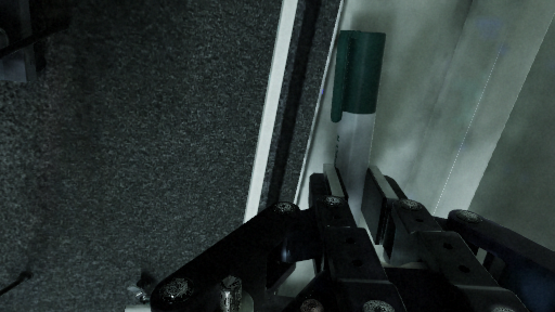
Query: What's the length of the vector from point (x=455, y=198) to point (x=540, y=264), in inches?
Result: Roughly 3.6 inches.
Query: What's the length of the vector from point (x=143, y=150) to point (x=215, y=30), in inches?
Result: Roughly 13.6 inches.
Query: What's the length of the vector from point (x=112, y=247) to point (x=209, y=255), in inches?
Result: Roughly 37.5 inches.
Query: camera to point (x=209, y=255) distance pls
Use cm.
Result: 9.0 centimeters.
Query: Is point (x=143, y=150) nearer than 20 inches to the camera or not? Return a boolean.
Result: false
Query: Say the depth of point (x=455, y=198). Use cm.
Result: 17.8 centimeters from the camera.
